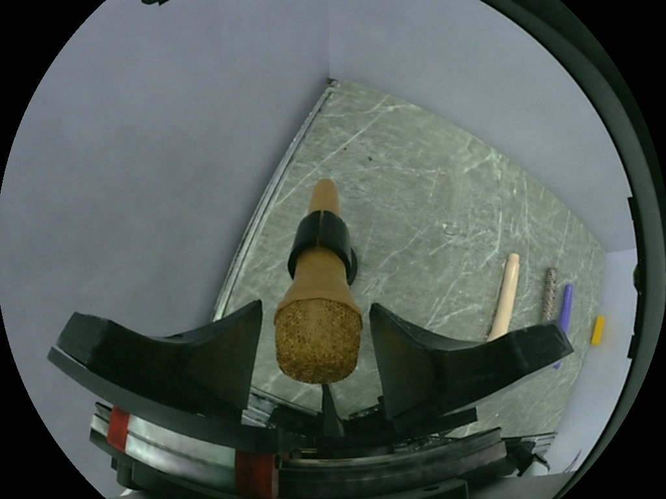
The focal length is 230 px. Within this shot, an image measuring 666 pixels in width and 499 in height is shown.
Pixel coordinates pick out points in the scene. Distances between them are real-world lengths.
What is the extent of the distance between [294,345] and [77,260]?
0.208 metres

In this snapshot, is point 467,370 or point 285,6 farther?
point 285,6

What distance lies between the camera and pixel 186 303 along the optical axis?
0.327 meters

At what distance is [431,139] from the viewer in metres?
0.450

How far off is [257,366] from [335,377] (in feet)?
1.158

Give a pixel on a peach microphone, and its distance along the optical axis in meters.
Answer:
[506, 301], 0.379 meters

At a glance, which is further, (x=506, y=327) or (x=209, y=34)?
(x=506, y=327)

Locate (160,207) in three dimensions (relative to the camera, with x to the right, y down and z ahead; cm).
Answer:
(-19.5, -4.7, 21.0)

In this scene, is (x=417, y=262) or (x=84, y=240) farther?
(x=417, y=262)

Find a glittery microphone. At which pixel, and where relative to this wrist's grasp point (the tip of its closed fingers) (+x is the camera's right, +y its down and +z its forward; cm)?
[548, 297], offset (53.9, 8.5, 24.8)

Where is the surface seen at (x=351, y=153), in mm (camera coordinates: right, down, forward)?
(37, -193, 438)

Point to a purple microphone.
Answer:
[562, 316]

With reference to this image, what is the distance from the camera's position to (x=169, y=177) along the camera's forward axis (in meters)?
0.206

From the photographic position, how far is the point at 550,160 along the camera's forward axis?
1.225 feet

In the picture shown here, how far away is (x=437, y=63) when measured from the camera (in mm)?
330

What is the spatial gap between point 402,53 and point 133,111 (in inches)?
18.85

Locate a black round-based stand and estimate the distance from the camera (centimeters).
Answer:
(334, 240), 15.1 centimeters

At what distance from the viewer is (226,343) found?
85 millimetres

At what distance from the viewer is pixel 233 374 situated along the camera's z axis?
3.51 inches

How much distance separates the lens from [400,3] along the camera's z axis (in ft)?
0.747

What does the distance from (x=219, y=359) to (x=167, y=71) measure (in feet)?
0.799
